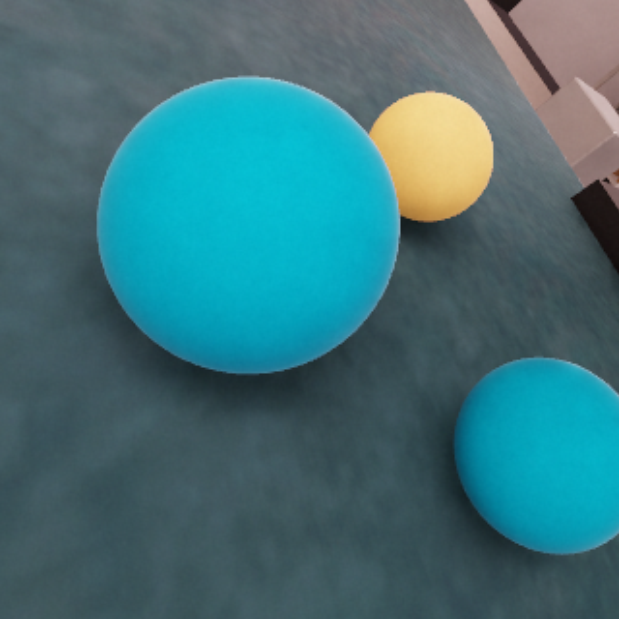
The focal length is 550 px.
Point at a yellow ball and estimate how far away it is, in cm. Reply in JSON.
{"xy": [449, 159], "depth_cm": 19.1}
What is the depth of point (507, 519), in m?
0.14
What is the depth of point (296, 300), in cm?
9.4
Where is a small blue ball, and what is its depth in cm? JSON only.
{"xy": [558, 480], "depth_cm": 12.9}
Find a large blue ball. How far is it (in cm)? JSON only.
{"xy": [258, 275], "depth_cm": 9.0}
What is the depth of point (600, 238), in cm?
37.8
